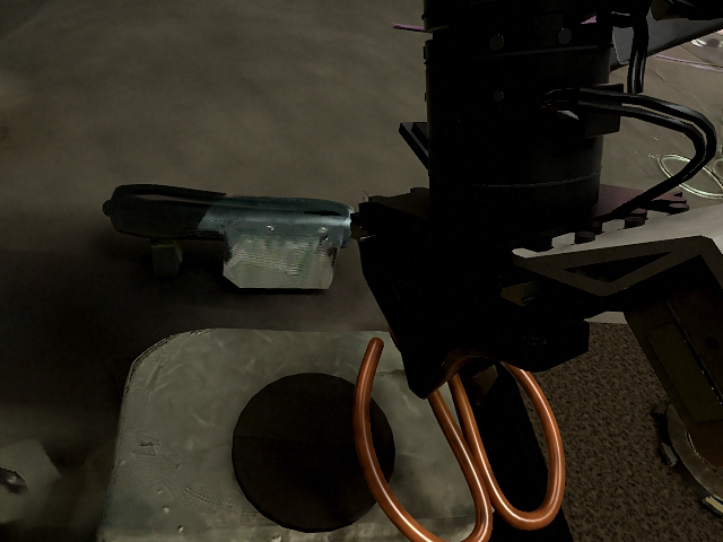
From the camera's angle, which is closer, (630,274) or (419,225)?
(630,274)

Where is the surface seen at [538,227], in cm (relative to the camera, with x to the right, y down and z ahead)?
(5.1, -1.3, 14.5)

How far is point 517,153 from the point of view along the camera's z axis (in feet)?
0.48

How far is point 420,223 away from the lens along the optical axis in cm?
16.6

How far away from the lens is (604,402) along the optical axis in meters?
0.45

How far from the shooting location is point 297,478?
0.848 feet

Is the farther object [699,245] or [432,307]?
[432,307]

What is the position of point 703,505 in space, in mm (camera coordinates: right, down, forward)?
(267, 183, 392)

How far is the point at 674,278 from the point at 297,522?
210mm

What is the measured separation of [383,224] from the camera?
0.19 m

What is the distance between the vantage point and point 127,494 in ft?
0.80

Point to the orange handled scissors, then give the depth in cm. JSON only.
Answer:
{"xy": [475, 453], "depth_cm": 23.3}

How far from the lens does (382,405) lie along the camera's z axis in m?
0.31

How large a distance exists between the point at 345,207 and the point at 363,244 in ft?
1.62

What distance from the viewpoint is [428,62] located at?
0.16 meters

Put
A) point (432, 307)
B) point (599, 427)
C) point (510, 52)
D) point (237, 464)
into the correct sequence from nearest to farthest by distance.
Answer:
1. point (510, 52)
2. point (432, 307)
3. point (237, 464)
4. point (599, 427)

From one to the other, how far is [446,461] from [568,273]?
0.20 m

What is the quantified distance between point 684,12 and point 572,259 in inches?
2.89
